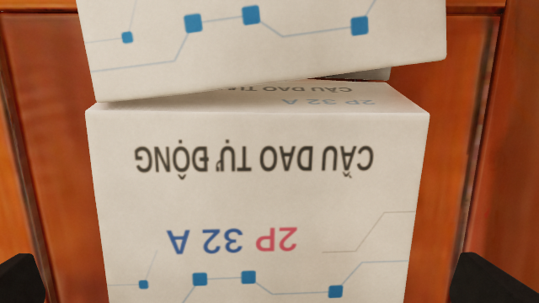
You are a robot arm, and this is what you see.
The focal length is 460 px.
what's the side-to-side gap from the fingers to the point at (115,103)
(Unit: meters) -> 0.029 m left.
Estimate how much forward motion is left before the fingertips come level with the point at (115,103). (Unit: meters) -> Around 0.016 m.
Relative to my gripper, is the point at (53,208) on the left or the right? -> Left.
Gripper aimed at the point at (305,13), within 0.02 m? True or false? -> False.
